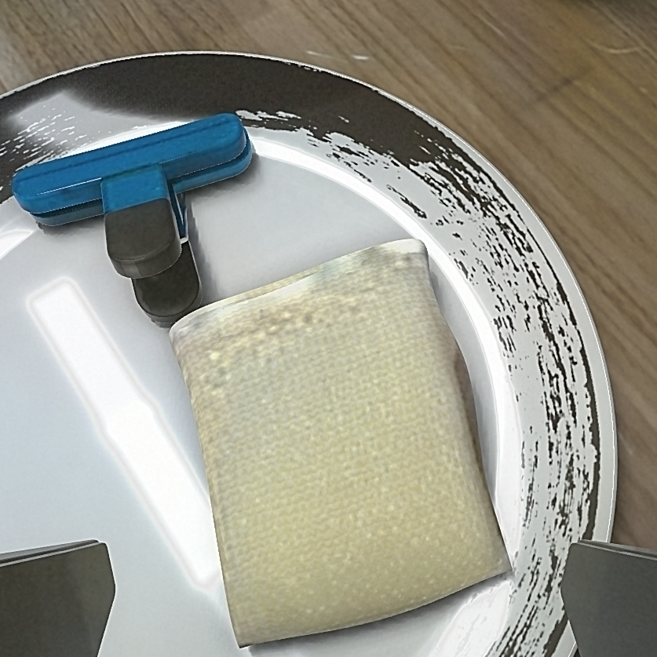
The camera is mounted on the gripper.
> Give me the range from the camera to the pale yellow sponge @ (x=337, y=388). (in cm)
21.4 centimeters
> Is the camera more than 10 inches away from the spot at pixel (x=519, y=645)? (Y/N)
N
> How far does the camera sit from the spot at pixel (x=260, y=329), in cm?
22.6 centimeters
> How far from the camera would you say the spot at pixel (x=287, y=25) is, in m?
0.302 meters
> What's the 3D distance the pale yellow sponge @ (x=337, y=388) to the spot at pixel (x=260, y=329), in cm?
3.0 centimeters
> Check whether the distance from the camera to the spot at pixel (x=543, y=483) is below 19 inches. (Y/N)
Y
